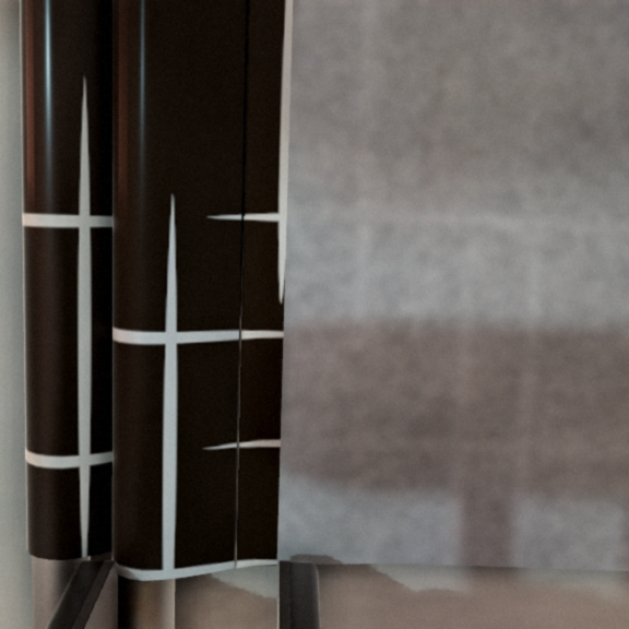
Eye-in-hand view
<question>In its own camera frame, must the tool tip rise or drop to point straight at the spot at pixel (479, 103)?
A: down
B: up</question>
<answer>B</answer>
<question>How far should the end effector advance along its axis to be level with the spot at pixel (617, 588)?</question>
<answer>11 mm</answer>
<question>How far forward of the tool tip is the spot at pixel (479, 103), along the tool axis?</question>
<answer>6 mm</answer>
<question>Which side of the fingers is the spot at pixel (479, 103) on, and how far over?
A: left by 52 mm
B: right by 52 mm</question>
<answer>B</answer>
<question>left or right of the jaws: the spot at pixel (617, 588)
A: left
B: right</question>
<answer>B</answer>
